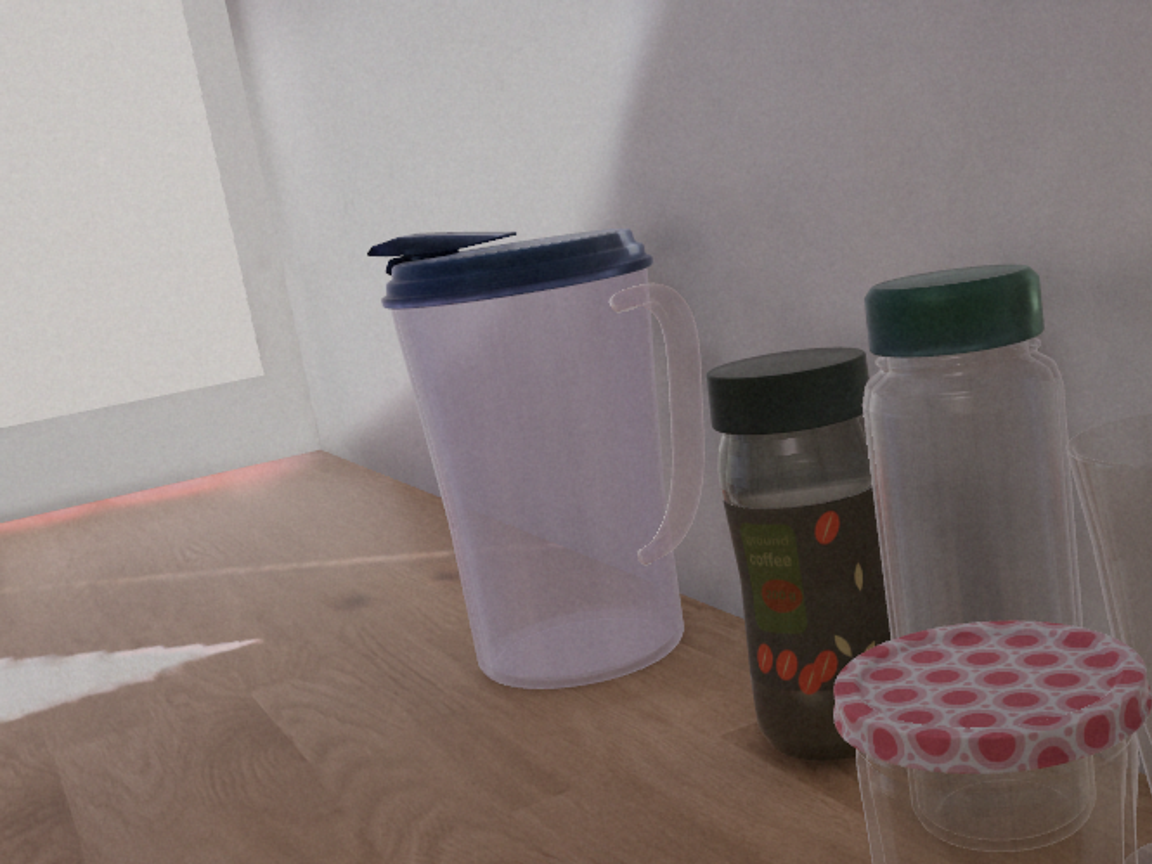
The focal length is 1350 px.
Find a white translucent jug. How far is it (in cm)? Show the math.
Location: (555, 615)
Edges: (538, 290), (602, 681)
Apparent size = √((602 − 538)² + (681 − 290)²) = 396 px
Physical size ≈ 19.8 cm
Distance = focal length × physical size ÷ apparent size = 1350 × 19.8 ÷ 396 = 67.5 cm
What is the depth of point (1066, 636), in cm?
39.5
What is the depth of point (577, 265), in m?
0.632
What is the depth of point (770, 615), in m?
0.546
